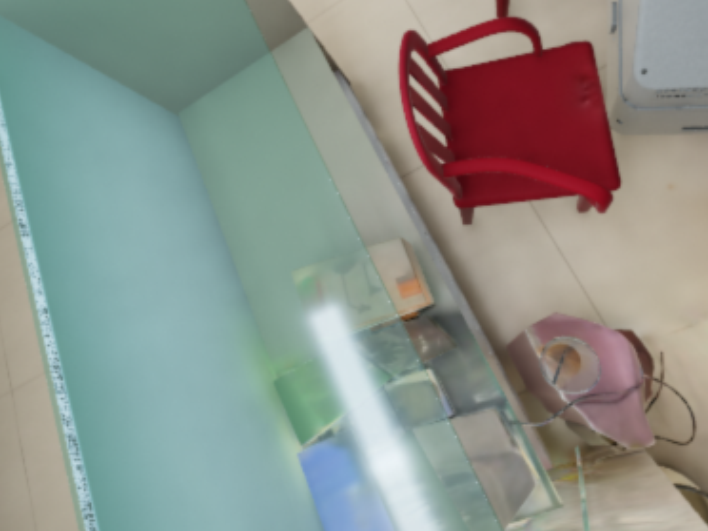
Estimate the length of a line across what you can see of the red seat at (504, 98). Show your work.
Actual size ≈ 38.6 cm
Endpoints: (493, 19), (519, 201)
Apparent size = √((519 - 493)² + (201 - 19)²) = 184 px
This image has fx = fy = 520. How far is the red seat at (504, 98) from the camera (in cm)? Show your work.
Depth = focal length × actual size / apparent size = 520 × 38.6 / 184 = 109.1 cm
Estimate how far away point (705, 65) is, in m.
1.004
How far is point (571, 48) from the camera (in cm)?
114.1
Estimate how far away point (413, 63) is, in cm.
103.4
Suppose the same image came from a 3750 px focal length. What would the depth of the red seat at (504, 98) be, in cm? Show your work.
Depth = focal length × actual size / apparent size = 3750 × 38.6 / 184 = 786.7 cm
